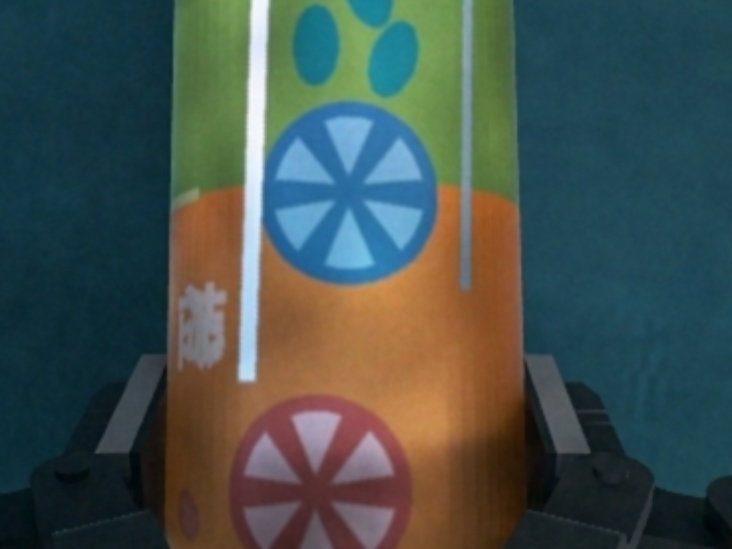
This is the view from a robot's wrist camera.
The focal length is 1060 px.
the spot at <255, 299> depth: 16 cm
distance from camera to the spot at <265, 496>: 15 cm
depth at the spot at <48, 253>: 28 cm
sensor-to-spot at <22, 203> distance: 28 cm
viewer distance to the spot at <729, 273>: 27 cm
